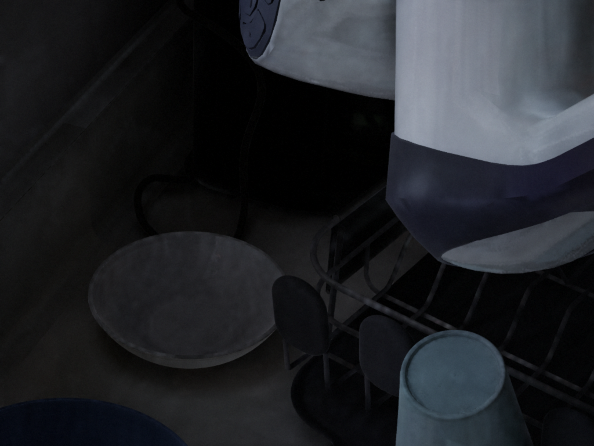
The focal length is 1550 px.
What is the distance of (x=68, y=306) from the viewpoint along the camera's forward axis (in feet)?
3.562

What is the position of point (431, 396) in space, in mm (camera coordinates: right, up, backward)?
(69, -89, -797)

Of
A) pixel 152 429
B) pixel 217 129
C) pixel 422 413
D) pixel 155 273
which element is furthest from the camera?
pixel 217 129

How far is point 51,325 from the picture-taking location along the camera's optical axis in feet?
3.505

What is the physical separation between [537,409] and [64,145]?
36.8 cm

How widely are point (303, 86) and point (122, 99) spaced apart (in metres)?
0.133

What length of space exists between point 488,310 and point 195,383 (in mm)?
207

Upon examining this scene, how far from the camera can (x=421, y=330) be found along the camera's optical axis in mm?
896

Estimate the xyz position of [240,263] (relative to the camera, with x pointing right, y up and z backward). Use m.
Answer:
(-0.040, -0.029, -1.096)

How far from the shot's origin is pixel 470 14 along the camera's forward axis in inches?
23.32

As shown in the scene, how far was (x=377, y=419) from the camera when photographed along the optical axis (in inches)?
38.28

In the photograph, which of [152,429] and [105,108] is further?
[105,108]

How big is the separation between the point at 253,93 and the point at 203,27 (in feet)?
0.201

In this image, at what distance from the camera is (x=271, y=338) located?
1.067 metres

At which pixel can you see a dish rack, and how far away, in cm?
(376, 337), 87.5 cm

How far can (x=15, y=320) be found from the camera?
1.054 meters

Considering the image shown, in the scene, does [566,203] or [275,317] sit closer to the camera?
[566,203]

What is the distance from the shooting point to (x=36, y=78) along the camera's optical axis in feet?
3.445

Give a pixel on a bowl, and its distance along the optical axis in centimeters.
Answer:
(156, 288), 109.1 centimeters
